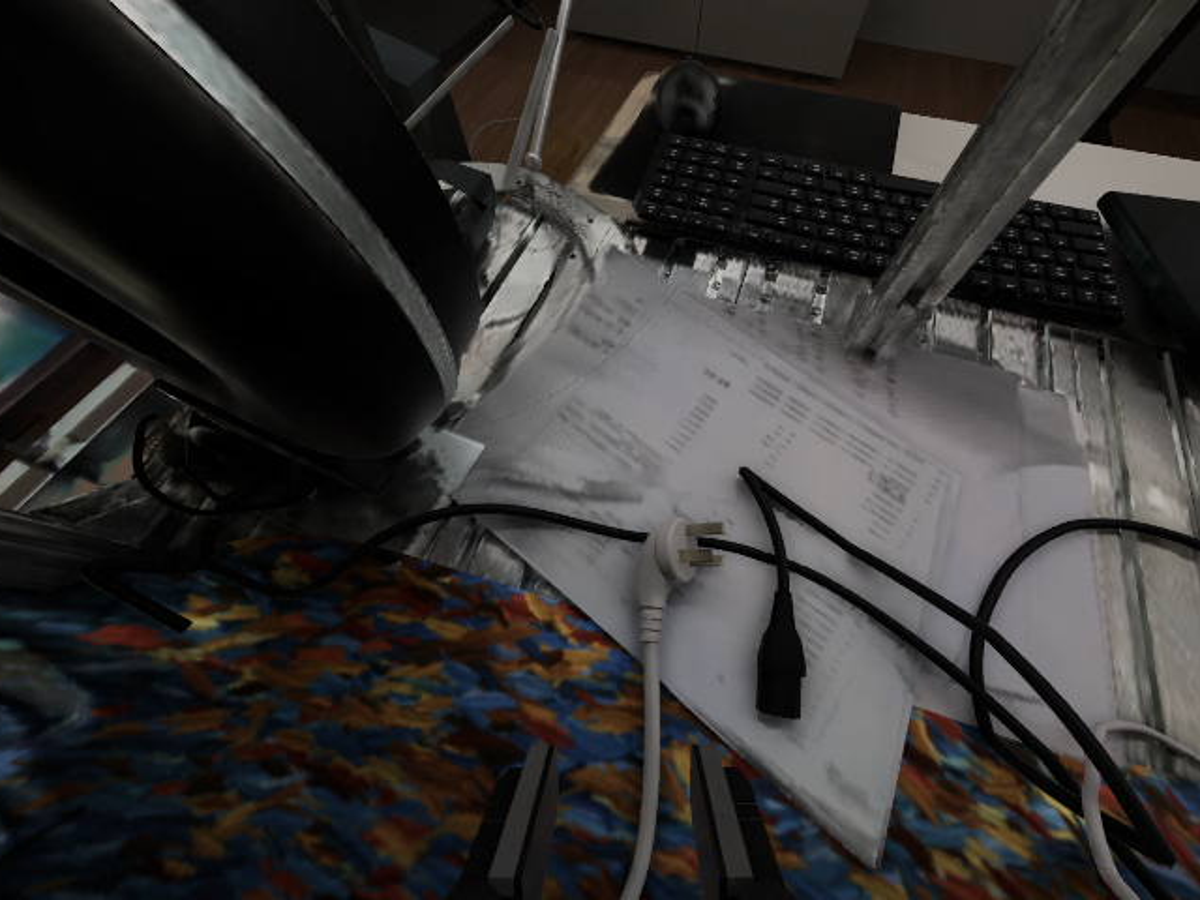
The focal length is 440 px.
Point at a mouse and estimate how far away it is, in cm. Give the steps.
Pixel: (696, 92)
Endpoints: (656, 98), (723, 98)
Apparent size = 723 - 656 = 67 px
True size ≈ 6.6 cm
Distance = focal length · true size / apparent size = 440 · 6.6 / 67 = 43.3 cm
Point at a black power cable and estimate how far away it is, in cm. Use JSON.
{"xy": [1142, 837], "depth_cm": 14.2}
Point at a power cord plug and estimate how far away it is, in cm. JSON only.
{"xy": [660, 552], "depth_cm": 21.7}
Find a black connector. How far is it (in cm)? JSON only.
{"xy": [782, 647], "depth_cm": 21.3}
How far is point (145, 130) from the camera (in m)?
0.088
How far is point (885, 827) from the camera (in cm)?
19.7
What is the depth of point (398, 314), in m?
0.138
